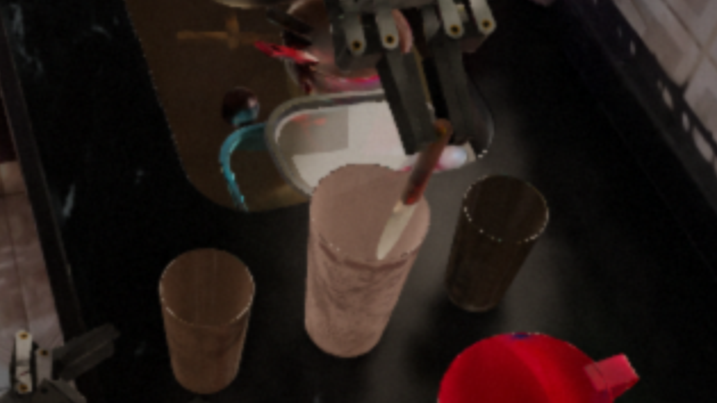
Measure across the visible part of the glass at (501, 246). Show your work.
Actual size ≈ 5.8 cm
Endpoints: (455, 231), (527, 256)
Size in pixels = sqrt((527 - 455)^2 + (256 - 231)^2) = 76 px
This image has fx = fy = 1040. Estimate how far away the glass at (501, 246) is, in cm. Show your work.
Depth = focal length * actual size / size in pixels = 1040 * 5.8 / 76 = 79.4 cm
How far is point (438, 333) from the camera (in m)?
0.843
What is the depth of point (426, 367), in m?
0.824
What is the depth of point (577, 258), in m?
0.899
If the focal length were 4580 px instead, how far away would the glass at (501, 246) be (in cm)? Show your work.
Depth = focal length * actual size / size in pixels = 4580 * 5.8 / 76 = 349.5 cm
